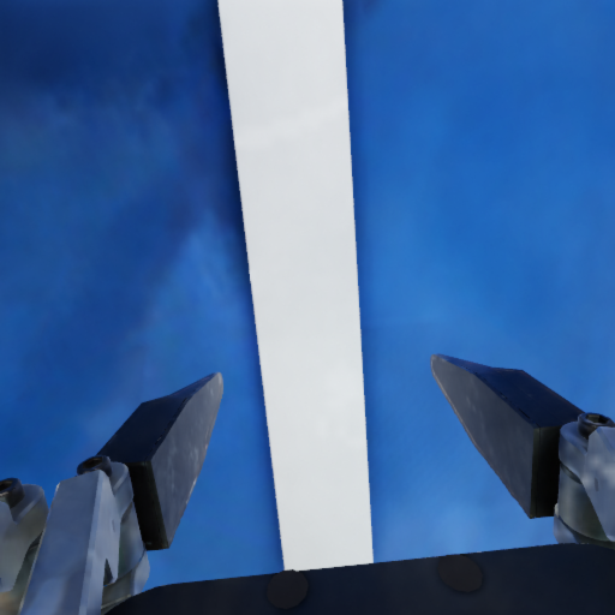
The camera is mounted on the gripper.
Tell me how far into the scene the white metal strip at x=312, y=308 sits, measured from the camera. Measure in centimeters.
The white metal strip at x=312, y=308 sits about 16.6 centimeters away.

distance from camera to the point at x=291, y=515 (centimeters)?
I'd say 18.9 centimeters.

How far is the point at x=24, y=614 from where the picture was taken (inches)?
About 1.4 inches.

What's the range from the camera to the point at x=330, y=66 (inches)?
Its depth is about 5.7 inches.

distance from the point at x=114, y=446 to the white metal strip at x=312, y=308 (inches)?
Somewhere around 4.0 inches.

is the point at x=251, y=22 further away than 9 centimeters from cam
yes

